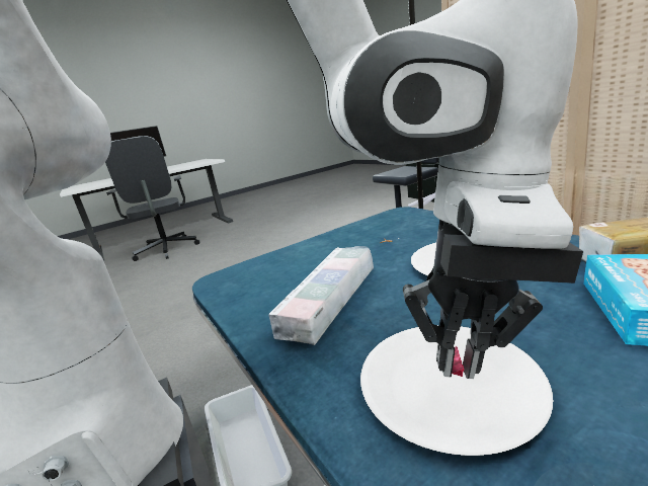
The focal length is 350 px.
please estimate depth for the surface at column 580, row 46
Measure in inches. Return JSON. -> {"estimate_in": 41.6}
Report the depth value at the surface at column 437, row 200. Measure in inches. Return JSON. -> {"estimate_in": 12.5}
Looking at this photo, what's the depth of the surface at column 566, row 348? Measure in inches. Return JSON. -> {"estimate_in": 17.7}
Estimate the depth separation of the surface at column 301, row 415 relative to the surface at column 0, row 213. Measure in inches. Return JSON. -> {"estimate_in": 6.6}
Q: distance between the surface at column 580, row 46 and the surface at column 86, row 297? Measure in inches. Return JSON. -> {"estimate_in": 54.5}
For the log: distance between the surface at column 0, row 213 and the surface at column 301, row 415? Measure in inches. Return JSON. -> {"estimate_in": 13.5}
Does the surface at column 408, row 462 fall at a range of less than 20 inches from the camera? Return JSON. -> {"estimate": true}
